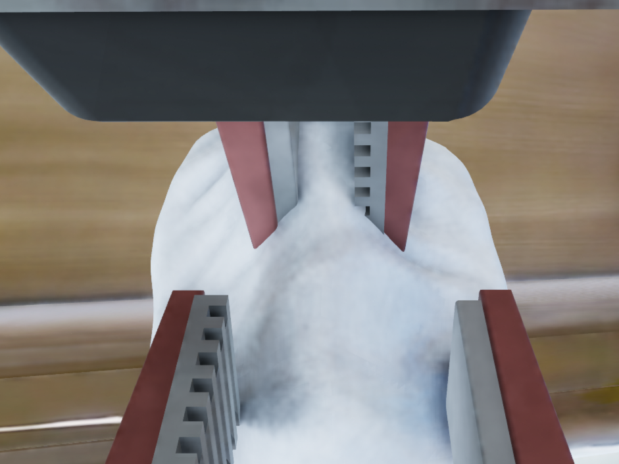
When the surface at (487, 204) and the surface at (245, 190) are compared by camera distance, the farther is the surface at (487, 204).
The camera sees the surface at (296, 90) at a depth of 3.9 cm.
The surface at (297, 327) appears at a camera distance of 9.9 cm.
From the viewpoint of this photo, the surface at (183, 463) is 7.6 cm away.
